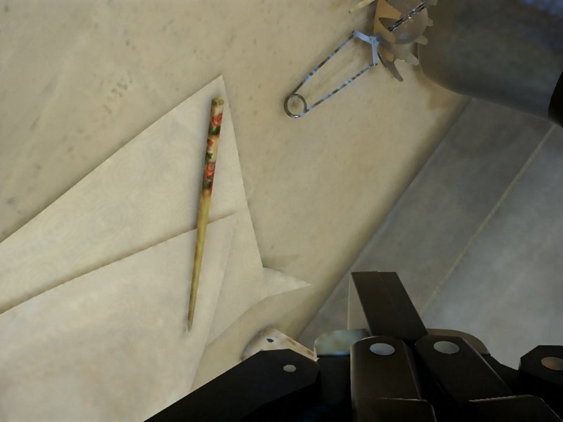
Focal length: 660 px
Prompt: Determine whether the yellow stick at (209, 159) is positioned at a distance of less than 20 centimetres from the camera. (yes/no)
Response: No.

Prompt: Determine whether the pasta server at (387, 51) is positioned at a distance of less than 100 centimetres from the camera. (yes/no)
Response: Yes.

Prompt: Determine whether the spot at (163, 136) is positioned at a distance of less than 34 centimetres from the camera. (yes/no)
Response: No.

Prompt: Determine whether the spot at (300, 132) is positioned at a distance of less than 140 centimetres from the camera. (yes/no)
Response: Yes.

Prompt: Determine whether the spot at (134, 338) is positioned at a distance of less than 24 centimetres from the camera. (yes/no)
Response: No.

